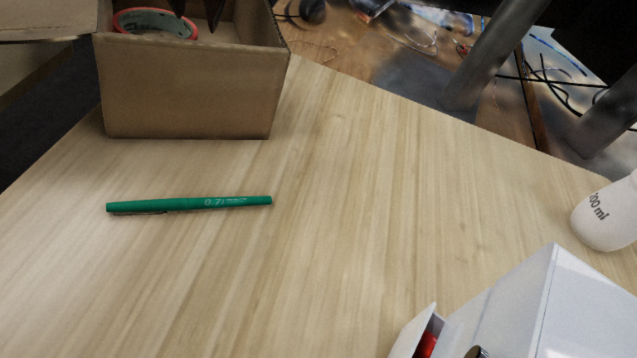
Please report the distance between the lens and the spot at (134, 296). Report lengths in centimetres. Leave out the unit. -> 28.7
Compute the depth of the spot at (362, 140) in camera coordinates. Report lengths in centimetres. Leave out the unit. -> 48.6
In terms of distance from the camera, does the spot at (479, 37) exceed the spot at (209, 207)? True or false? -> true
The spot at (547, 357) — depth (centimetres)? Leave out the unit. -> 16.3
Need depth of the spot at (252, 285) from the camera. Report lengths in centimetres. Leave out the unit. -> 32.0
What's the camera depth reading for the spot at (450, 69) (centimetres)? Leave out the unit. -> 89.8
